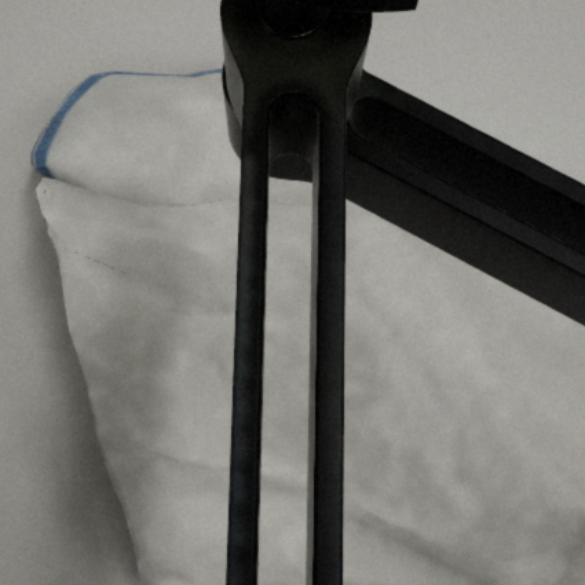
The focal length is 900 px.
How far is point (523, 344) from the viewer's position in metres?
0.312

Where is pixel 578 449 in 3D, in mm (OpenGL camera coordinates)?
(96, -53, -299)

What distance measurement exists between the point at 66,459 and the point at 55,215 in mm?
109

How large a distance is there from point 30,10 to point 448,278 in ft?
0.790

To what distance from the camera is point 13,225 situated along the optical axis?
15.60 inches

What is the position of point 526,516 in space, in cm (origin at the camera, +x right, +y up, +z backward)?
(7.7, -7.4, -29.3)

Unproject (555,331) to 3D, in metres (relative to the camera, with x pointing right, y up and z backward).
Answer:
(0.095, -0.014, -0.323)

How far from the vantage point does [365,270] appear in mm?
317

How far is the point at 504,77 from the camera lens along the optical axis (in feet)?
1.370

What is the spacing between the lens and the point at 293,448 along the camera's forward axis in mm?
331

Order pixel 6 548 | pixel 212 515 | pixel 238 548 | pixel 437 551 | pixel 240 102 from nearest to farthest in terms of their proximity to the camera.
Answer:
1. pixel 238 548
2. pixel 240 102
3. pixel 437 551
4. pixel 212 515
5. pixel 6 548

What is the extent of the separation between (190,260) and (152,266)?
0.57 inches

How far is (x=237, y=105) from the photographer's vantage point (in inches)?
6.52

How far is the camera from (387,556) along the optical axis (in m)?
0.319

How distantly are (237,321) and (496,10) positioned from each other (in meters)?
0.336

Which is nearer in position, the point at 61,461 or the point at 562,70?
the point at 61,461

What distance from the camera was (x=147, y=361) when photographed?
0.328m

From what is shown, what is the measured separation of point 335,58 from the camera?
5.88 inches

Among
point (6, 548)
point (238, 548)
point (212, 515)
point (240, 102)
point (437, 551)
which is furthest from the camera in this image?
point (6, 548)

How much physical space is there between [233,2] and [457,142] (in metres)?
0.052

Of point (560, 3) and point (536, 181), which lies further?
point (560, 3)

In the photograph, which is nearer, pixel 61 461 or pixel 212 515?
pixel 212 515

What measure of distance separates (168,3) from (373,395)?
0.724 feet
